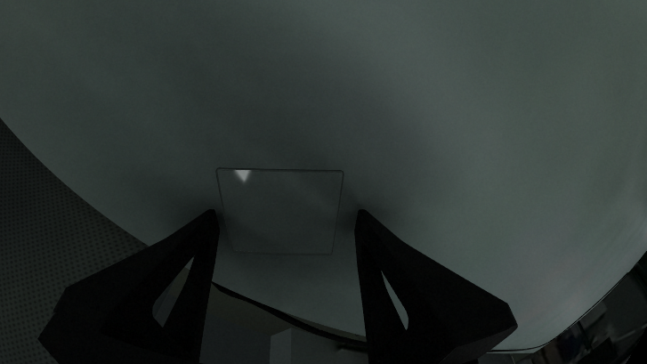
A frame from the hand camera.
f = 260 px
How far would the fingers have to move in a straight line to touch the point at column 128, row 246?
12.9 cm
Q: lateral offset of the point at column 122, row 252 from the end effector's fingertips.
12.1 cm to the left
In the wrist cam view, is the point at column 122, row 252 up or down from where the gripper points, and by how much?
5.0 cm down
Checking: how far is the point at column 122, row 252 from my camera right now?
14.7 cm
